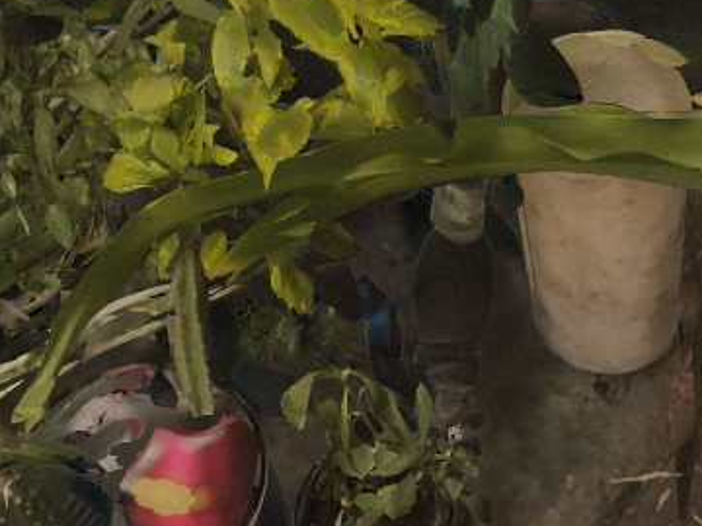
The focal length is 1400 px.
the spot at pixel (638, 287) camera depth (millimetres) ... 881
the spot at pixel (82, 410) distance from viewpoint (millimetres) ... 835
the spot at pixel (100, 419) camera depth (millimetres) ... 846
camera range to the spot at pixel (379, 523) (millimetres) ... 784
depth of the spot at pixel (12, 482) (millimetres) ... 761
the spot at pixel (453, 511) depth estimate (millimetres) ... 764
